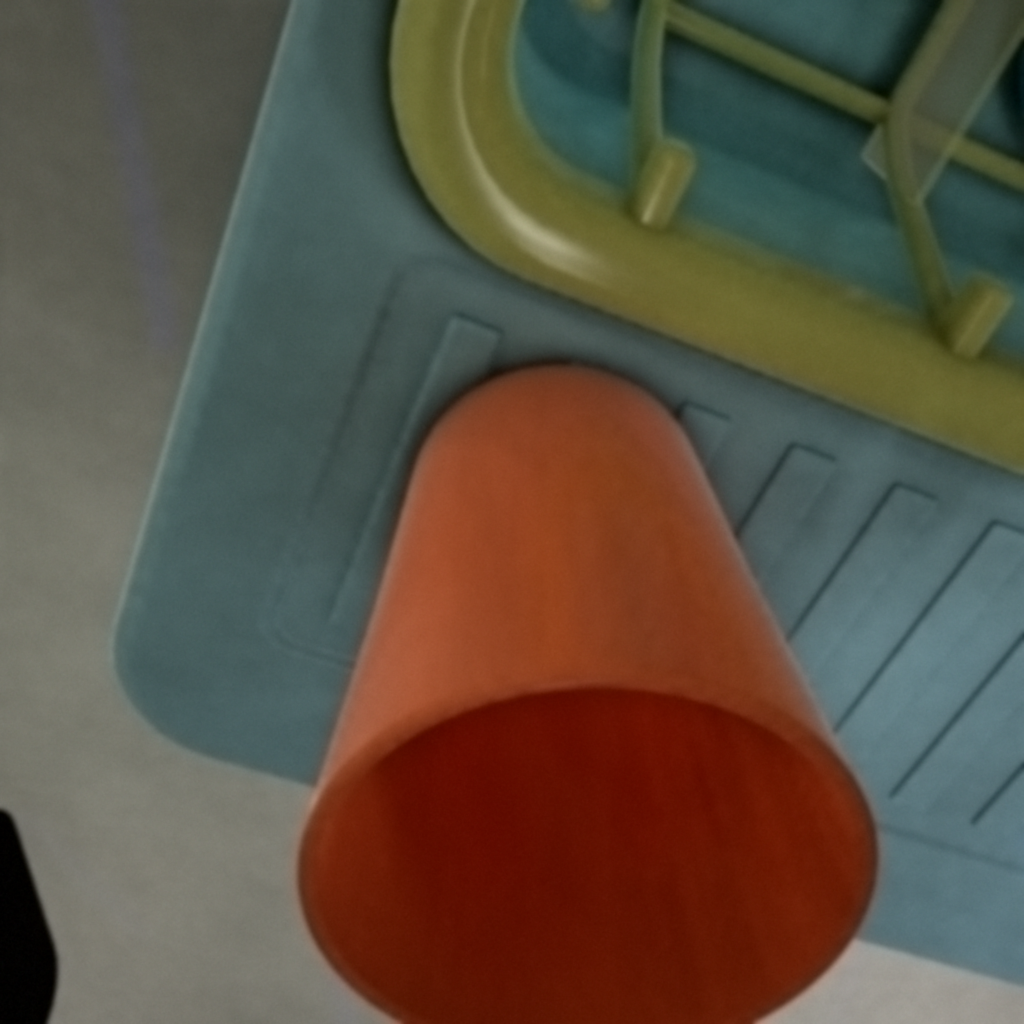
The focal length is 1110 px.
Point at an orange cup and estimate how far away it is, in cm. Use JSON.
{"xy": [560, 706], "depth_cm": 12.0}
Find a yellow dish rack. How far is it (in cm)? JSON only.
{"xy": [510, 167], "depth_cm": 10.1}
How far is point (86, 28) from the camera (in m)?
0.18
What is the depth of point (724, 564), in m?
0.09
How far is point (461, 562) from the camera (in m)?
0.09
